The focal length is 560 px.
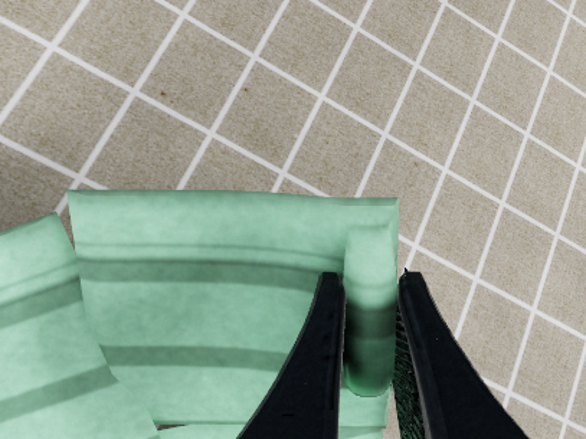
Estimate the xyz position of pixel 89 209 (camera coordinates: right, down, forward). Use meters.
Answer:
(-0.053, -0.003, 0.151)

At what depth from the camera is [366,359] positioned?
123 millimetres

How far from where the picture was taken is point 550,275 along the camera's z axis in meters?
0.306

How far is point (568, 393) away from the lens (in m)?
0.294

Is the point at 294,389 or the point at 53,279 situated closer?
the point at 294,389

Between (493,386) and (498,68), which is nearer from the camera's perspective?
(493,386)

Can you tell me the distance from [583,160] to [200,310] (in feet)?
0.889

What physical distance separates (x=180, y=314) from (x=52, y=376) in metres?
0.043

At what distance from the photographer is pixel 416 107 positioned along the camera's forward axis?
11.98 inches

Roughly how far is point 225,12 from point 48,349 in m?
0.189

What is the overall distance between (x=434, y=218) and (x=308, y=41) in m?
0.115

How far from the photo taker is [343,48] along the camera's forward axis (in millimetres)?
300

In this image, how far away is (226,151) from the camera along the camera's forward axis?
273mm

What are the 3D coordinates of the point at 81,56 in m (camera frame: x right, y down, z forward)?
(-0.096, -0.074, 0.265)

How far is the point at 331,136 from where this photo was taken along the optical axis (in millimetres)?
288

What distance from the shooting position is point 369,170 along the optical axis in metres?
0.290

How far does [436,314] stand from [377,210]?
31 millimetres

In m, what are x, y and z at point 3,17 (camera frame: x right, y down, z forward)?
(-0.127, -0.089, 0.260)

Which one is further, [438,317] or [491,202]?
[491,202]

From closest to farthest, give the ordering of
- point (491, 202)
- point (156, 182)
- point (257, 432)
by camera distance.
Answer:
point (257, 432) < point (156, 182) < point (491, 202)

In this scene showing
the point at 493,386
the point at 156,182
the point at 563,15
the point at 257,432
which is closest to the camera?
the point at 257,432

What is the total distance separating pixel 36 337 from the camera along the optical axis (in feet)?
0.543

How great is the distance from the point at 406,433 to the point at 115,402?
0.298 feet
